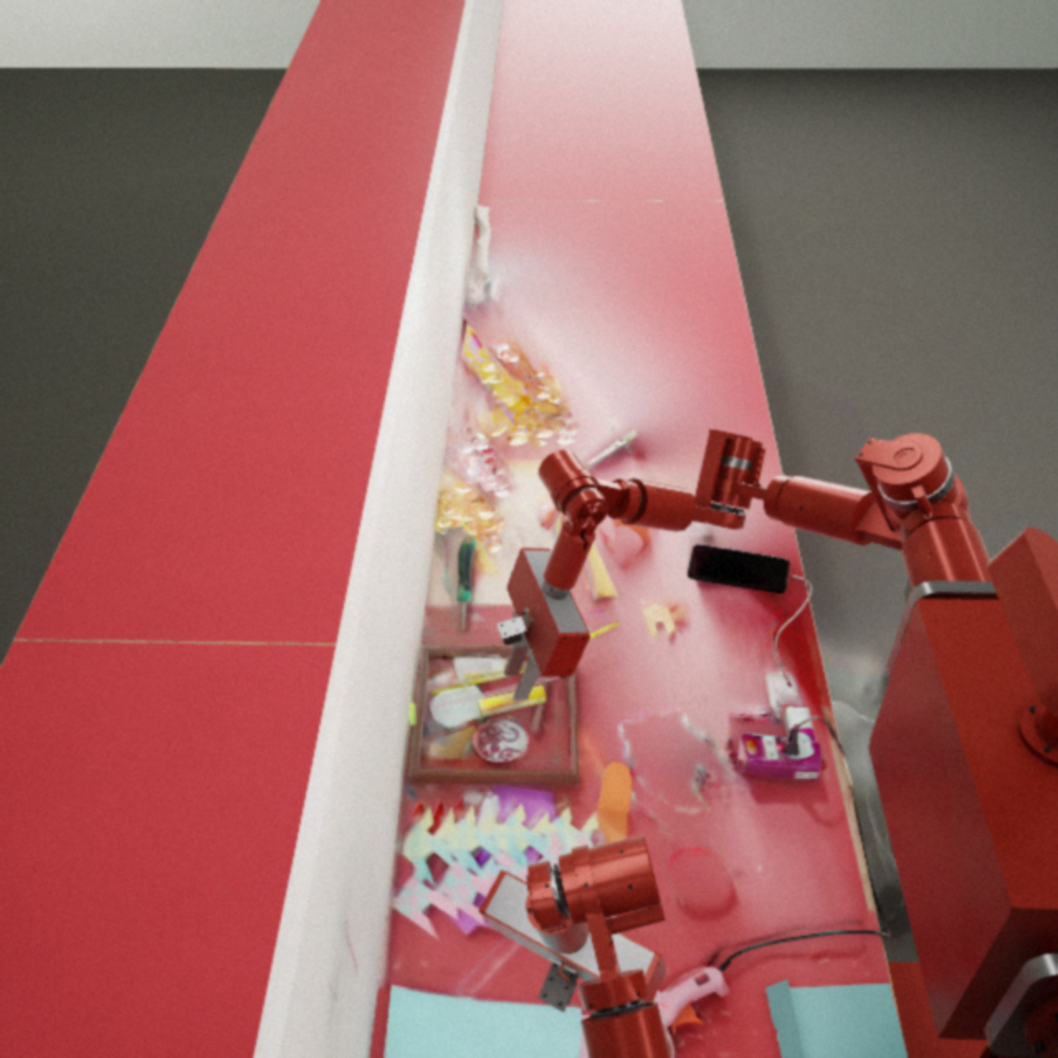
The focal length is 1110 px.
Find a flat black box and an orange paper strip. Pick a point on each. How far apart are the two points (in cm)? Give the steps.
Flat black box: pixel (718, 566), depth ≈ 174.7 cm
Orange paper strip: pixel (607, 817), depth ≈ 143.0 cm
Difference in the image plane ≈ 36.8 cm
Depth difference = 174.7 − 143.0 = 31.7 cm
Total distance = √(difference in the image plane² + depth difference²) = √(36.8² + 31.7²) = 48.6 cm
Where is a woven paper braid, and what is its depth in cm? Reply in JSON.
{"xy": [566, 838], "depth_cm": 140.3}
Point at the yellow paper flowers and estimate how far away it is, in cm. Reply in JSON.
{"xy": [521, 420], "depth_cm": 199.8}
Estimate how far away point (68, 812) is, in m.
1.445
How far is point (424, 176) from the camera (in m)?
2.761
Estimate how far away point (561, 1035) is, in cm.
122.6
